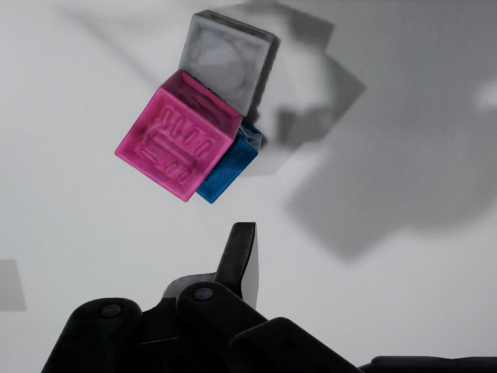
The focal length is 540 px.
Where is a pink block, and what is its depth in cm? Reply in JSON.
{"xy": [185, 150], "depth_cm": 32.9}
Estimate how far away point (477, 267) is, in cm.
47.9
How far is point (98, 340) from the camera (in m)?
0.10
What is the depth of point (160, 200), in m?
0.46
